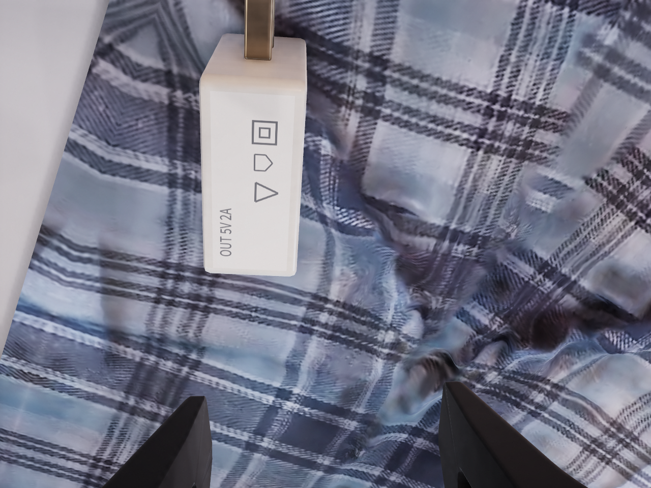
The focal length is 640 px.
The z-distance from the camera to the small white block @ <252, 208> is 150 mm.
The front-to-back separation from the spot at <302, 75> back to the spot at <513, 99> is 45 mm.
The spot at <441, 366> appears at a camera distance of 236 mm.
